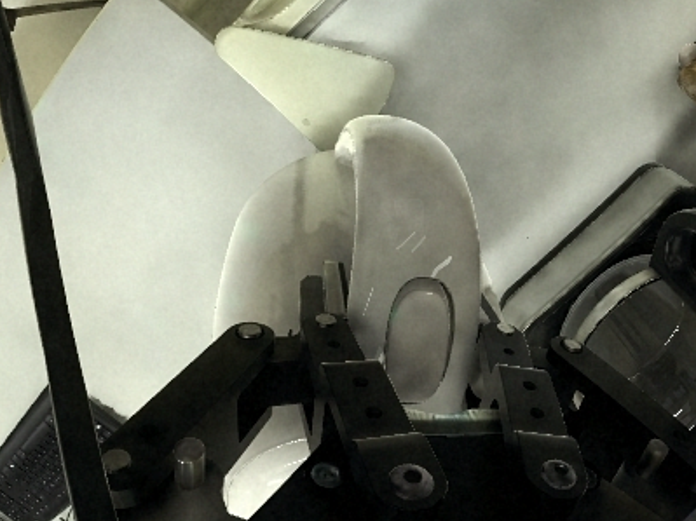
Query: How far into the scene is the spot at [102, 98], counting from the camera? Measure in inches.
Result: 16 inches
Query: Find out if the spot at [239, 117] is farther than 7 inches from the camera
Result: Yes
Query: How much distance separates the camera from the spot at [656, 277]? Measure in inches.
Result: 12 inches
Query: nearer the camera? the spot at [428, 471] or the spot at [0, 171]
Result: The spot at [428, 471]
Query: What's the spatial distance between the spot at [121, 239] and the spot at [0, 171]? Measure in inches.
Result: 6 inches
